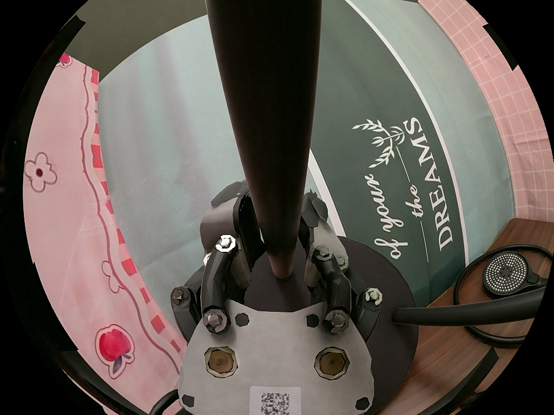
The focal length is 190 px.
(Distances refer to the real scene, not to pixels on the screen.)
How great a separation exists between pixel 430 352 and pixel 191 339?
39.1 cm

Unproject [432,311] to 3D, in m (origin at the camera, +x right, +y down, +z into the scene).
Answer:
(0.163, 0.110, 0.136)

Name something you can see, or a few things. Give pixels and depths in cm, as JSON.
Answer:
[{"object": "black shower hose", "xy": [473, 263], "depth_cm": 29.0}]

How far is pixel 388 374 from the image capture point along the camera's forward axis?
6.31 inches

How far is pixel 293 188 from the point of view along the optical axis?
0.06 m

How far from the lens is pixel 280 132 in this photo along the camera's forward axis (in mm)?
40

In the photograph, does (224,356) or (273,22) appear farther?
(224,356)

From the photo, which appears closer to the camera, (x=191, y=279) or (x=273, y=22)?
(x=273, y=22)

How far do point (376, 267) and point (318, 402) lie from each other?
0.693ft

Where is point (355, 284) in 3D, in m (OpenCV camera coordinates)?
(0.038, 0.038, 0.084)

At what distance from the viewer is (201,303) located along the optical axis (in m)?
0.06

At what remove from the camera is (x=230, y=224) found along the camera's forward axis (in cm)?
8.5

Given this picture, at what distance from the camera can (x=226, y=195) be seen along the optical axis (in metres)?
0.09

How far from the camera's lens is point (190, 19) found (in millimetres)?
988

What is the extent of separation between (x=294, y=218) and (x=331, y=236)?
0.03 metres

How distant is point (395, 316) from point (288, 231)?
214 millimetres

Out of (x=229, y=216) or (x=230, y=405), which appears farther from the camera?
(x=229, y=216)

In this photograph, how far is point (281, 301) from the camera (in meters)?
0.20
